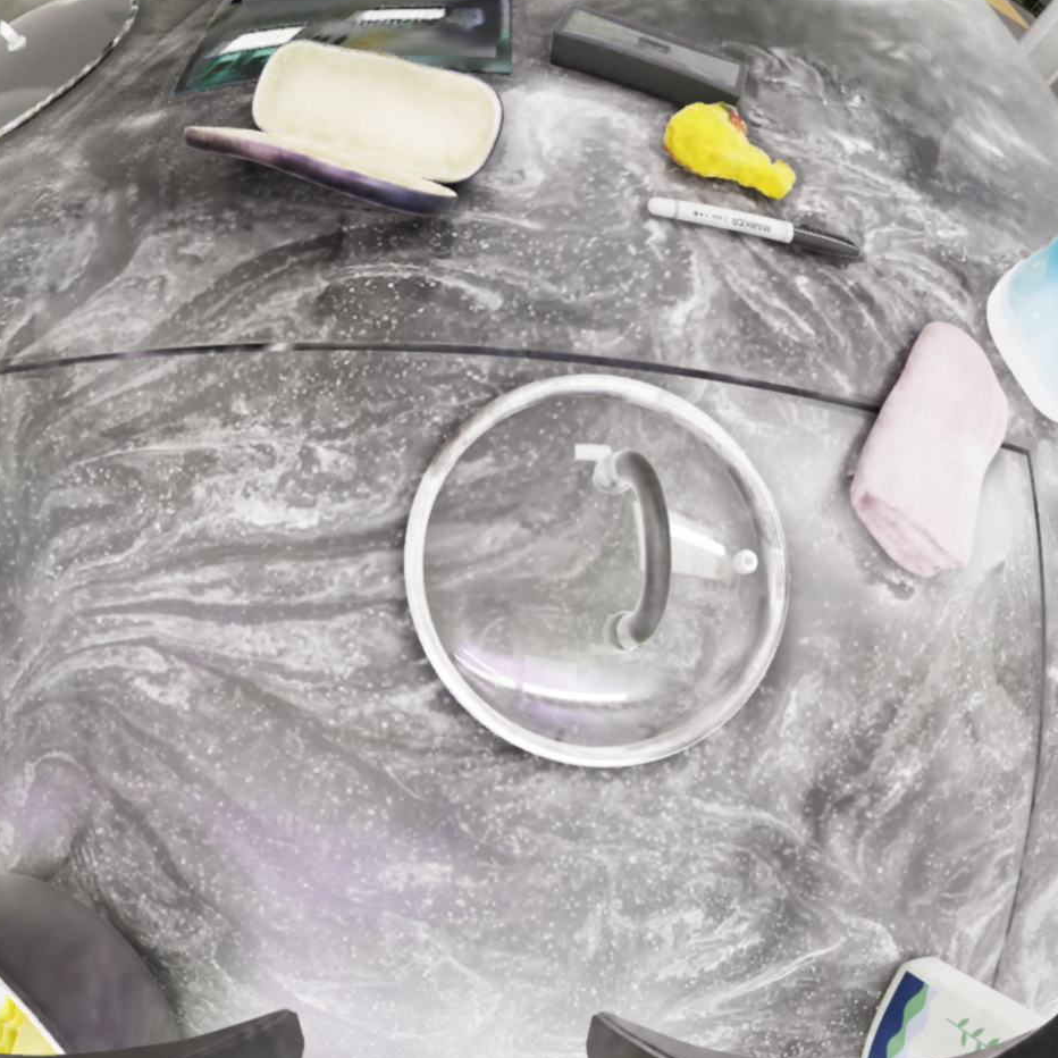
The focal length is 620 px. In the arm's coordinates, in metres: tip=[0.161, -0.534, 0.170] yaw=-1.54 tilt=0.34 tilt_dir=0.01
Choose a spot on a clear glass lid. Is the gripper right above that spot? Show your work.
Clear glass lid: at (605, 651)
Going straight down, the gripper lands at: (449, 828)
Gap right in the image ≈ 0.060 m
Gap up in the image ≈ 0.075 m
Image right, in the arm's axes = (cos(yaw), sin(yaw)) = (cos(-1.54), sin(-1.54)) = (0.031, -1.000)
Image up, in the arm's axes = (-sin(yaw), cos(yaw)) = (1.000, 0.031)
Move = gap right * image right + gap up * image up = 0.060 * (0.031, -1.000) + 0.075 * (1.000, 0.031) = (0.077, -0.058) m
New position = tip + move = (0.161, -0.534) + (0.077, -0.058) = (0.238, -0.592) m
Distance to move = sqrt(0.077^2 + (-0.058)^2) = 0.096 m
Lined up (within 0.02 m)? 0.096 >= 0.02, so no
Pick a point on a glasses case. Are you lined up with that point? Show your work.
Glasses case: at (353, 128)
Going straight down, the gripper lands at: (449, 828)
Gap right in the image ≈ -0.055 m
Gap up in the image ≈ 0.363 m
Image right, in the arm's axes = (cos(yaw), sin(yaw)) = (cos(-1.54), sin(-1.54)) = (0.031, -1.000)
Image up, in the arm's axes = (-sin(yaw), cos(yaw)) = (1.000, 0.031)
Move = gap right * image right + gap up * image up = -0.055 * (0.031, -1.000) + 0.363 * (1.000, 0.031) = (0.361, 0.066) m
New position = tip + move = (0.161, -0.534) + (0.361, 0.066) = (0.522, -0.468) m
Distance to move = sqrt(0.361^2 + 0.066^2) = 0.367 m
Lined up (within 0.02 m)? 0.367 >= 0.02, so no
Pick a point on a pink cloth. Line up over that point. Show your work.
Pink cloth: at (926, 463)
Going straight down, the gripper lands at: (449, 828)
Gap right in the image ≈ 0.233 m
Gap up in the image ≈ 0.161 m
Image right, in the arm's axes = (cos(yaw), sin(yaw)) = (cos(-1.54), sin(-1.54)) = (0.031, -1.000)
Image up, in the arm's axes = (-sin(yaw), cos(yaw)) = (1.000, 0.031)
Move = gap right * image right + gap up * image up = 0.233 * (0.031, -1.000) + 0.161 * (1.000, 0.031) = (0.168, -0.228) m
New position = tip + move = (0.161, -0.534) + (0.168, -0.228) = (0.329, -0.762) m
Distance to move = sqrt(0.168^2 + (-0.228)^2) = 0.283 m
Lined up already (within 0.02 m)? 0.283 >= 0.02, so no
